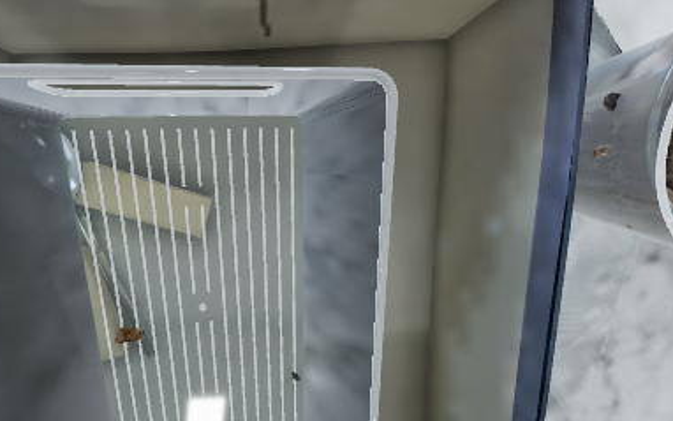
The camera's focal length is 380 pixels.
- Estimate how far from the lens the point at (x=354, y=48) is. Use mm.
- 264 mm from the camera.
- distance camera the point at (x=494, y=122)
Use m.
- Approximately 0.225 m.
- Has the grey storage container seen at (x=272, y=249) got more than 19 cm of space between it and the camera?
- yes
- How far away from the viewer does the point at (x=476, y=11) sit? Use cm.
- 23.4 cm from the camera.
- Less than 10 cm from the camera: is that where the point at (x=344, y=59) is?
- no
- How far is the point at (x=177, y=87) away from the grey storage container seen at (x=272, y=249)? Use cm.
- About 11.7 cm.
